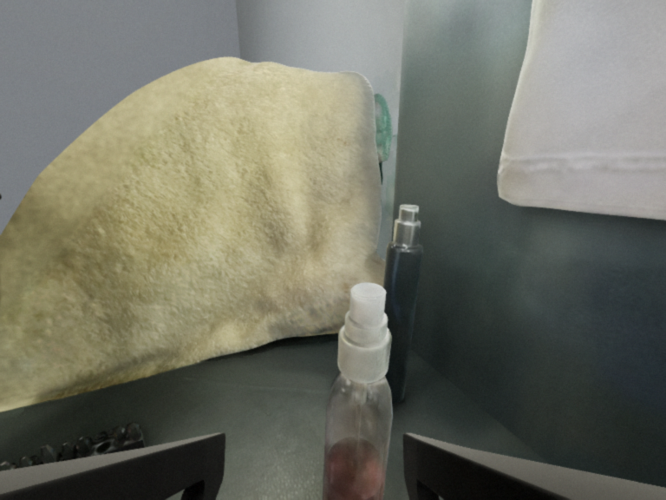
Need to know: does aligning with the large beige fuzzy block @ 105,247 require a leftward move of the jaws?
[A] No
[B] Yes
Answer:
[B]
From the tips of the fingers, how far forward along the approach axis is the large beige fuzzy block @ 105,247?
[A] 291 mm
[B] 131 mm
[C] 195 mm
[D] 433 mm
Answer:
[B]
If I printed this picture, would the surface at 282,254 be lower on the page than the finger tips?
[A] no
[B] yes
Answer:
[A]
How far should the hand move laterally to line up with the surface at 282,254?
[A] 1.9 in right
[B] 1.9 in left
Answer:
[B]
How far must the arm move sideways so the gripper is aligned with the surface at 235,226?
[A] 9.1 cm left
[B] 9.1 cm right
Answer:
[A]
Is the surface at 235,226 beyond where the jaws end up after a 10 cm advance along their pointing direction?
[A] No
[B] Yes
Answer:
[B]
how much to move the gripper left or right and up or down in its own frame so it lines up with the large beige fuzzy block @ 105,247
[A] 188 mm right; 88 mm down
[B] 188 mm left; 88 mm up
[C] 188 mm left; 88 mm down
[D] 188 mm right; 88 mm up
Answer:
[B]
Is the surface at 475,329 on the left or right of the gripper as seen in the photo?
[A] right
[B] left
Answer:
[A]
